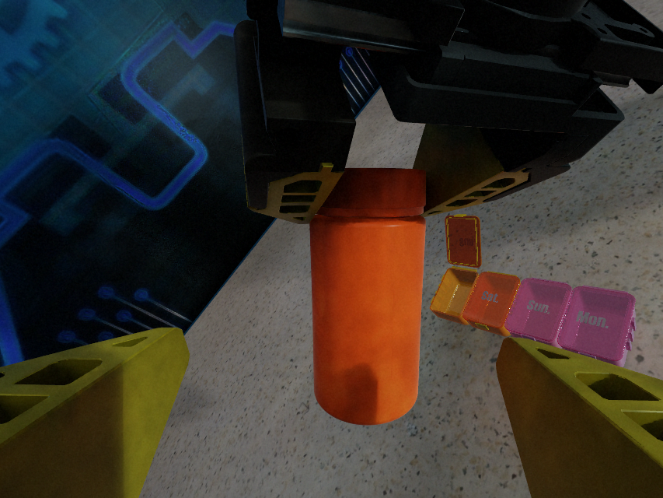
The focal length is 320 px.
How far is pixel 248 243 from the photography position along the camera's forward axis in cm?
58.9

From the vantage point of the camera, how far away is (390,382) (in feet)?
0.44

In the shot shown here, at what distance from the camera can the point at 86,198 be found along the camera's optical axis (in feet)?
1.51

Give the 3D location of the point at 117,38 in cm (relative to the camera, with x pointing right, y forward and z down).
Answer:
(-28.0, 45.0, -27.9)

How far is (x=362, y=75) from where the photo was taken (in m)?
0.66

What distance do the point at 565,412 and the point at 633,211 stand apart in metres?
0.22

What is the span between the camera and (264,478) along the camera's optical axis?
27.1cm

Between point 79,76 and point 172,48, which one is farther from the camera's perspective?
point 172,48

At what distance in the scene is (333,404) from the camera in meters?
0.14

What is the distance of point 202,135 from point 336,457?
481 mm

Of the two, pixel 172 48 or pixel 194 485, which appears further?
pixel 172 48

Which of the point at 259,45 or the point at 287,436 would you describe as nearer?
the point at 259,45

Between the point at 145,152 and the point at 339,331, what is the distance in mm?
478

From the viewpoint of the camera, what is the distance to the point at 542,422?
71 millimetres

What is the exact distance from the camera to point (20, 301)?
17.53 inches

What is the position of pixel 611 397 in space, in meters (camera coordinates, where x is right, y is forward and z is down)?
(0.063, 0.068, 0.034)

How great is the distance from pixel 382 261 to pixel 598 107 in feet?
0.27

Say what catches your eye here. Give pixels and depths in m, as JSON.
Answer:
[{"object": "orange cylindrical pill container", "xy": [350, 340], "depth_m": 0.131}]
